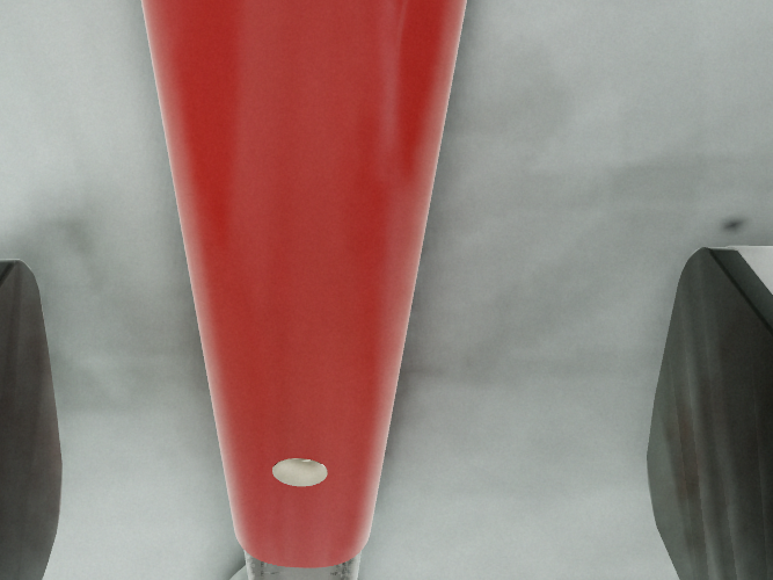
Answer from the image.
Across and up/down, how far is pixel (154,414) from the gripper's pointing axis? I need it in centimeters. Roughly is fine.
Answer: The in-plane displacement from the gripper axis to pixel (154,414) amounts to 2 centimeters to the left and 2 centimeters down.
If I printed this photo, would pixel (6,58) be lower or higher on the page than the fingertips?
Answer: In the photo, pixel (6,58) appears higher than the fingertips.
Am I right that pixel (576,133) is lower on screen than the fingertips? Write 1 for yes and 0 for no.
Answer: 0.
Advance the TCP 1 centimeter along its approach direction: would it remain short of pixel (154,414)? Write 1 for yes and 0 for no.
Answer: 1
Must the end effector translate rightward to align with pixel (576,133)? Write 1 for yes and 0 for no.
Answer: 1
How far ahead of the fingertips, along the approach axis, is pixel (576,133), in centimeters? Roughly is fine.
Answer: Counting only the direction the gripper points, pixel (576,133) is ahead of the jaw tips by 1 centimeter.
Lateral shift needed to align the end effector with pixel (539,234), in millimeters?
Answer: Seen from the wrist camera, pixel (539,234) is offset from the fingertips by 15 millimeters to the right.
